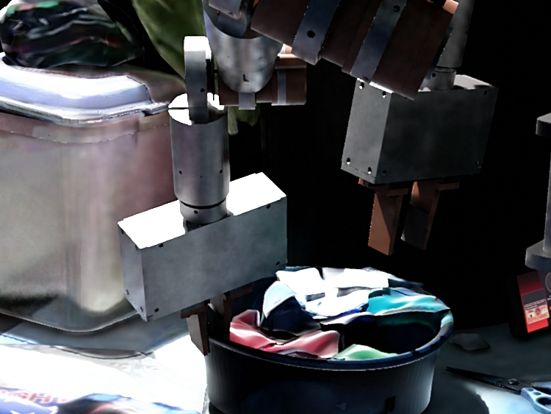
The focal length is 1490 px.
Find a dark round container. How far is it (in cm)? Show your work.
Location: (292, 406)
Edges: (207, 389), (434, 370)
Span in the image = √((434 - 207)² + (389 - 370)²) = 228 px
Physical span ≈ 21.7 cm
Depth = focal length × physical span / span in the image = 1490 × 21.7 / 228 = 141.8 cm
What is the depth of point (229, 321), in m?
1.38
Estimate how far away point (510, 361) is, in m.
1.60
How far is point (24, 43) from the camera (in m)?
1.60
